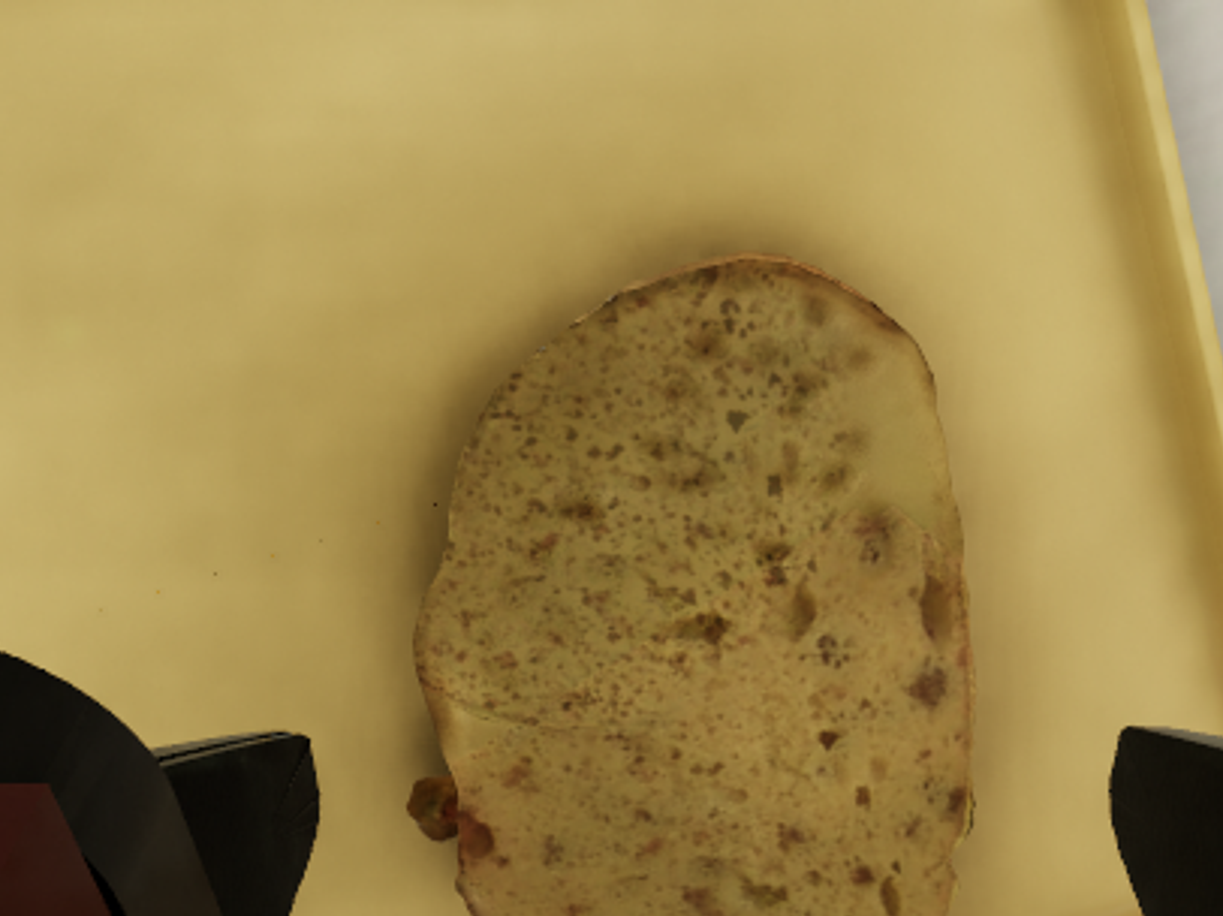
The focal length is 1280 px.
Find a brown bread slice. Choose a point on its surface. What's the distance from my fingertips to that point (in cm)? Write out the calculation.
Where the fingertips would meet: pixel (719, 709), depth ≈ 14.0 cm
Brown bread slice: pixel (778, 507), depth ≈ 17.4 cm
Forward = object depth − fingertip depth = 17.4 − 14.0 = 3.4 cm
Right of the fingertips ≈ 0.8 cm
Down from the fingertips ≈ -2.1 cm
Distance = √(forward² + right² + down²) = √(3.4² + 0.8² + (-2.1)²) = 4.1 cm
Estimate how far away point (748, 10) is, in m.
0.176
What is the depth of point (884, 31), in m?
0.177
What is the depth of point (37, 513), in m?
0.197
